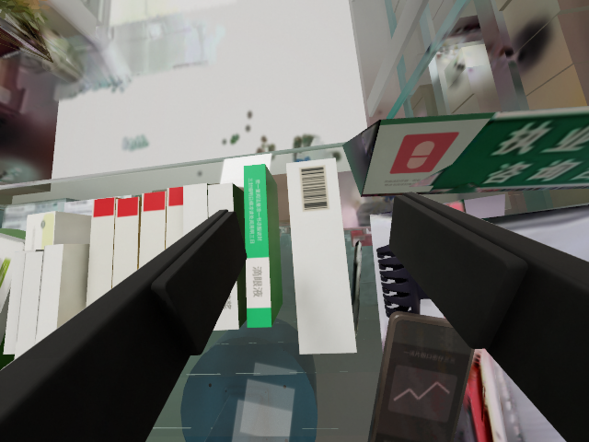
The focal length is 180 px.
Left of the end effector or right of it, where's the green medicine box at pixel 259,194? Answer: Should be left.
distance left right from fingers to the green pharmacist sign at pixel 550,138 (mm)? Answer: My estimate is 196 mm right.
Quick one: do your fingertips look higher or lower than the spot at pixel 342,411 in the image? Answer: In the image, the fingertips appear higher than the spot at pixel 342,411.
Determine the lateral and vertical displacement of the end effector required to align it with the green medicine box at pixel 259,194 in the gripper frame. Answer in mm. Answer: The gripper should go 44 mm left and 14 mm down.
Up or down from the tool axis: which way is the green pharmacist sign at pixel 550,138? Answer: It's up in the gripper's frame.
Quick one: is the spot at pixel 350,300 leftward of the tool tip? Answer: Nope.
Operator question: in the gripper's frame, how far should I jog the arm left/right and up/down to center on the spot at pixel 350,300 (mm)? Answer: Aligning the claw with the spot at pixel 350,300 in the gripper's own frame takes 28 mm right and 63 mm down.
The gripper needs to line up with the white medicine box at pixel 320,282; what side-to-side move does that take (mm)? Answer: 9 mm right, approximately.
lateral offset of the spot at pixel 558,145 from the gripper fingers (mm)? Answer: That's 210 mm right.
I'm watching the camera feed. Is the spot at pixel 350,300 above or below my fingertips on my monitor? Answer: The spot at pixel 350,300 appears below the fingertips in the photo.
